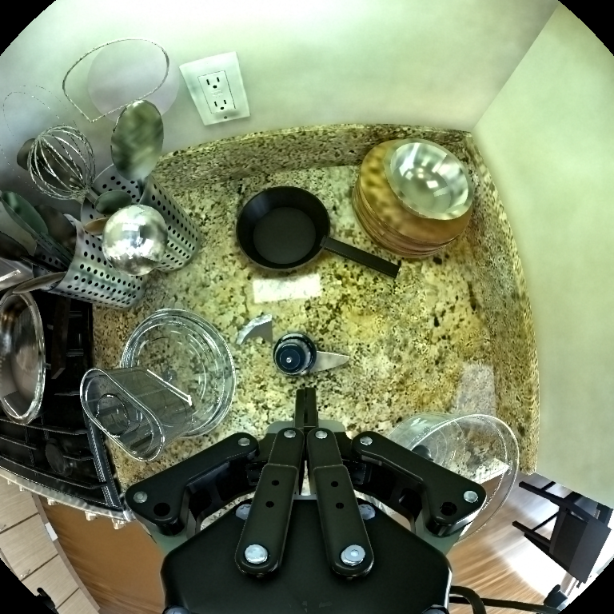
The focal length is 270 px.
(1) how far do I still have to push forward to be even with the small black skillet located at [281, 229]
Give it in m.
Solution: 0.322 metres
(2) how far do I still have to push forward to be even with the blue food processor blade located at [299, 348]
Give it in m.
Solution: 0.139 metres
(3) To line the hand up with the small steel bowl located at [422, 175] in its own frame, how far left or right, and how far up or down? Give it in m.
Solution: right by 0.180 metres / up by 0.198 metres
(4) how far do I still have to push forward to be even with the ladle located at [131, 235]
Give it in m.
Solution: 0.078 metres
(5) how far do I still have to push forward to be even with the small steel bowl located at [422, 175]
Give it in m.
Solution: 0.271 metres
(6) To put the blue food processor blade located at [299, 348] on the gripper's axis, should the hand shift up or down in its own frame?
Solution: down
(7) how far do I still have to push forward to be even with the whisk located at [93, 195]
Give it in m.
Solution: 0.146 metres
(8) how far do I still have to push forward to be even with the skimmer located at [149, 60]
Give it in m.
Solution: 0.024 metres
